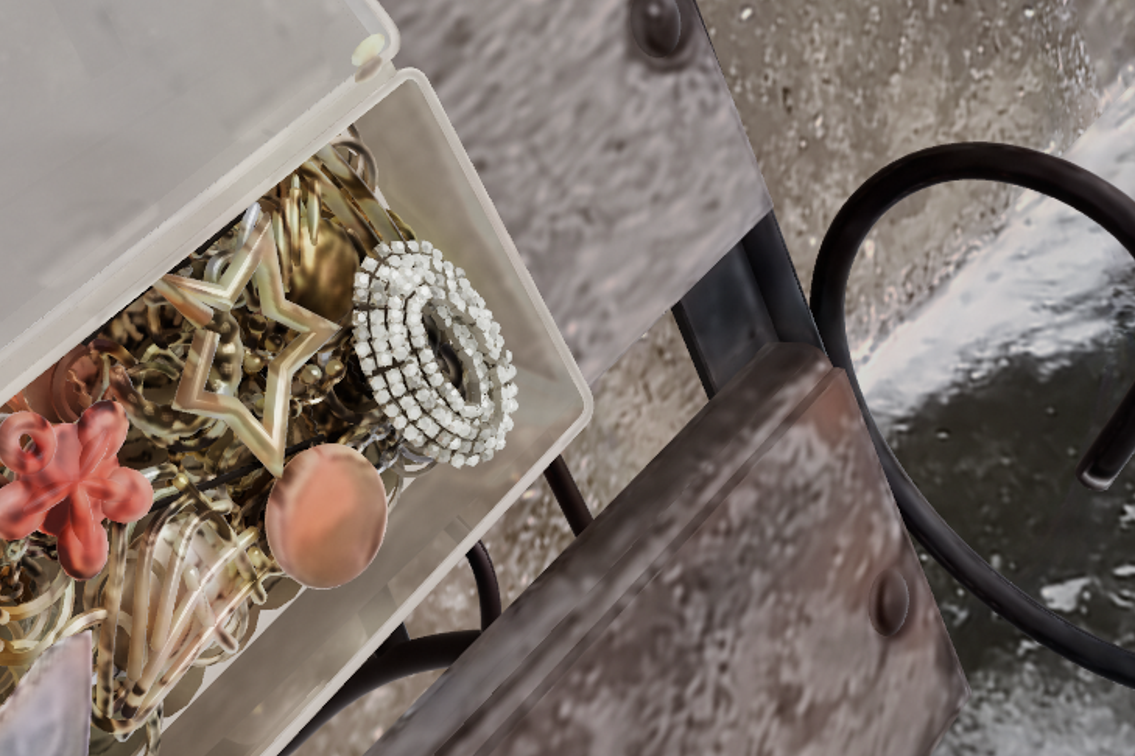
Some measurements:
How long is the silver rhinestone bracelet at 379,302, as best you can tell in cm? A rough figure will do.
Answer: 4
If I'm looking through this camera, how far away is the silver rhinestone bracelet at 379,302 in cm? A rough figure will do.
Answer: 29
